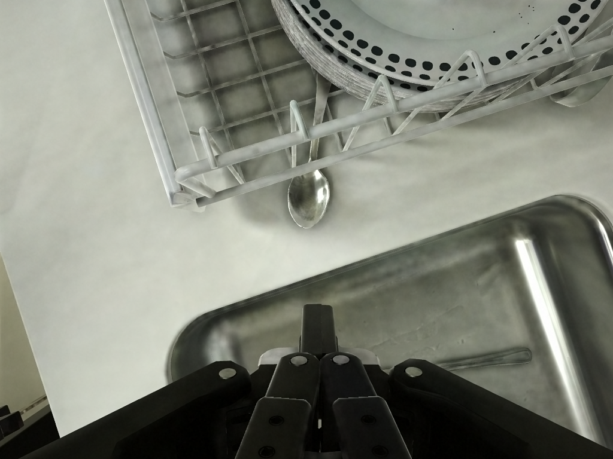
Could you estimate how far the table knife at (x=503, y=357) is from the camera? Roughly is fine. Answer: 55 cm.
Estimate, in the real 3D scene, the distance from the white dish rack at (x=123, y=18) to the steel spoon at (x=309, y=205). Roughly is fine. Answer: 20 cm.
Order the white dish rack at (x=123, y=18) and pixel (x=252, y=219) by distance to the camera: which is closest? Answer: The white dish rack at (x=123, y=18).
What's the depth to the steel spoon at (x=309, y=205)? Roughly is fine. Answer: 41 cm.
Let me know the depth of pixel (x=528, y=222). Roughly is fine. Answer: 53 cm.
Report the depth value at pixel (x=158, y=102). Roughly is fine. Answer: 29 cm.
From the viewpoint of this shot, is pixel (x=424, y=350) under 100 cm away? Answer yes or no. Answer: Yes.
